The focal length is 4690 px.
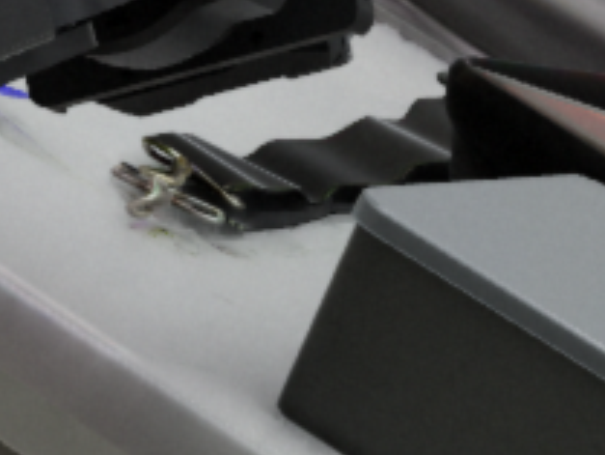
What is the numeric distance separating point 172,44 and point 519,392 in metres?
0.186

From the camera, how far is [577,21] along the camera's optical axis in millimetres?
2023

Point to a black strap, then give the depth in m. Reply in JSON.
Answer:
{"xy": [316, 184], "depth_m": 1.703}

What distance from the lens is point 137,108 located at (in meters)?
1.341

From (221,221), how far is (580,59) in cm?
46.6

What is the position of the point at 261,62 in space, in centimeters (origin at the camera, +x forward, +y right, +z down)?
(132.4, -1.1, -4.7)

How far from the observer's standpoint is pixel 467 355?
140.3 cm

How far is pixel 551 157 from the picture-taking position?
1631 mm

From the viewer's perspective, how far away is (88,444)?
4.894ft

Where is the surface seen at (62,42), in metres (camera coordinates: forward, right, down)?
(1.173, -0.060, -0.046)

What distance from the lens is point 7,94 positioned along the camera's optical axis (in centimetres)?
158.7

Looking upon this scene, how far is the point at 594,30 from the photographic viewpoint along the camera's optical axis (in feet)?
6.626

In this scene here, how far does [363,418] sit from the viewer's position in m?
1.420
